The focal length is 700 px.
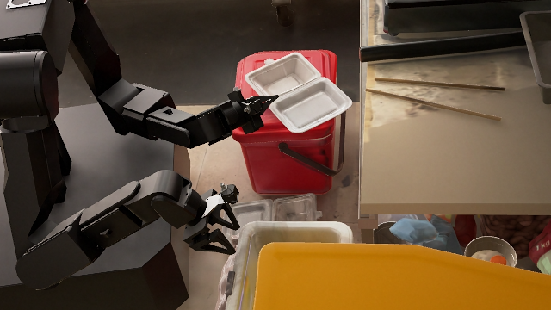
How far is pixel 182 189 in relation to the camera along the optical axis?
52.41 inches

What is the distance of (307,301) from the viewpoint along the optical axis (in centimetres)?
90.7

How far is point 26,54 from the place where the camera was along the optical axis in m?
1.253

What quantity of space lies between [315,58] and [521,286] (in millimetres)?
1090

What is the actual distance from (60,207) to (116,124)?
248mm

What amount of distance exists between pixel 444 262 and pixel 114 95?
1.055 meters

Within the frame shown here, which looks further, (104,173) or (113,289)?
(104,173)

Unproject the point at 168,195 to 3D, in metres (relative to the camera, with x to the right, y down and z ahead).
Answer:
(-0.194, 0.072, 1.266)

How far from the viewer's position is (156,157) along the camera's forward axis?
5.773ft

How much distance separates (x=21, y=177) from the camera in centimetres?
131.1

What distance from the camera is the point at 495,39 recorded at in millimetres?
1315

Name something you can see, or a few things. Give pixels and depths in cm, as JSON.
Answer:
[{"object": "long black cylinder", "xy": [424, 48], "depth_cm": 132.2}, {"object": "wooden chopstick", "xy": [492, 87], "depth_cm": 124.2}, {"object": "white foam container", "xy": [304, 109], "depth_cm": 170.2}]

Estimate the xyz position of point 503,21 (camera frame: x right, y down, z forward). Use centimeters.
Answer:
(43.4, -25.4, 133.7)

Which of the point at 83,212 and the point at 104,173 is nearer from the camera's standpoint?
the point at 83,212

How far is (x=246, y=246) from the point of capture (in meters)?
1.524

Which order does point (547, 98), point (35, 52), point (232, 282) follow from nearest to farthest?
point (547, 98)
point (35, 52)
point (232, 282)

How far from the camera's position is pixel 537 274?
2.939ft

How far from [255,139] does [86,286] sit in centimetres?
51.5
